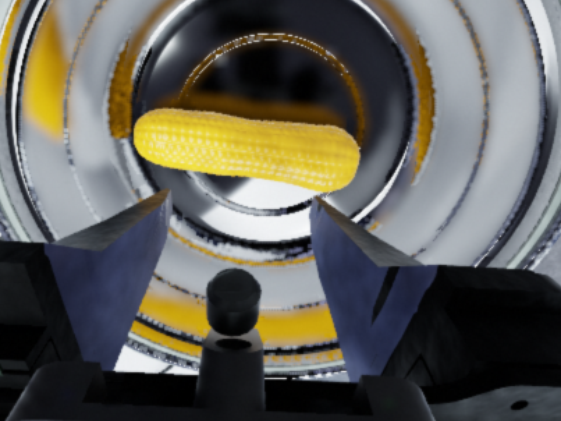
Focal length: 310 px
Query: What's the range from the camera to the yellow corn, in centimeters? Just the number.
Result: 17
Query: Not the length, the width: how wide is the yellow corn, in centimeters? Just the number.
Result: 3
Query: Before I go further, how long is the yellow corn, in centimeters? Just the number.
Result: 13
